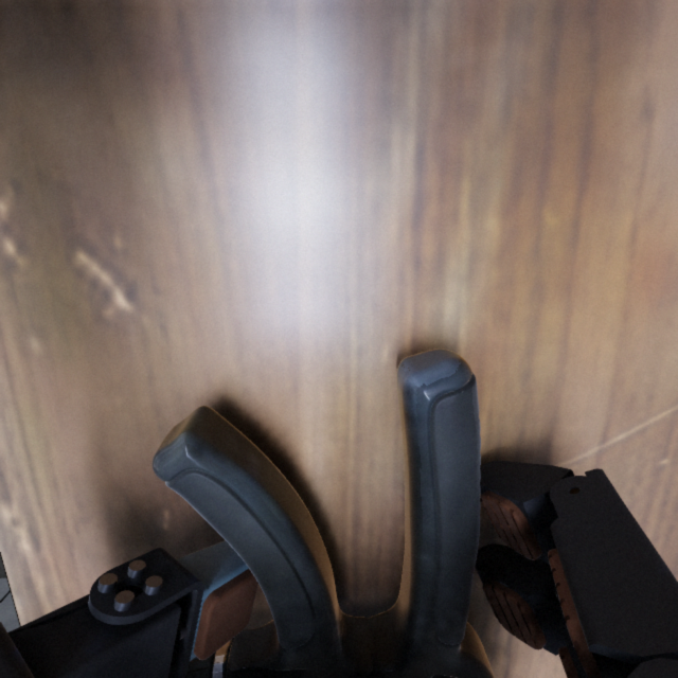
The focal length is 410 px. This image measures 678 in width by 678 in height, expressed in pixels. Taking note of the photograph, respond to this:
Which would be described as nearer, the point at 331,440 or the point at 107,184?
the point at 107,184

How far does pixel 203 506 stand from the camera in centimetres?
10.3

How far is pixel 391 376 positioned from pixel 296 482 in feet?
0.161

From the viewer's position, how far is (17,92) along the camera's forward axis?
0.347 feet

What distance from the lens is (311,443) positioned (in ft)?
0.441

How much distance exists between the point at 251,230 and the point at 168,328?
39 millimetres

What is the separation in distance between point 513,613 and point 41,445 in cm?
15.3

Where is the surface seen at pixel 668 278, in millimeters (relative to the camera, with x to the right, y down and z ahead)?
(94, -17, 118)

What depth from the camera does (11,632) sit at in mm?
84

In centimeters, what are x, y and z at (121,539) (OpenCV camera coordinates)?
(-7.7, 7.1, 14.6)

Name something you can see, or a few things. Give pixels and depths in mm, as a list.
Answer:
- black hand grip exerciser (337,643): 123 mm

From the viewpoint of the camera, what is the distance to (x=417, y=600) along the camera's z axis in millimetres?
119

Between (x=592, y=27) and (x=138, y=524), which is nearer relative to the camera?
(x=592, y=27)

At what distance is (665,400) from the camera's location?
130 millimetres

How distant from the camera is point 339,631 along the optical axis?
0.129 meters

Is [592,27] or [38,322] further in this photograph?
[38,322]

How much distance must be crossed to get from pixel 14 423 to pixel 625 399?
194 mm

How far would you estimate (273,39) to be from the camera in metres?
0.102
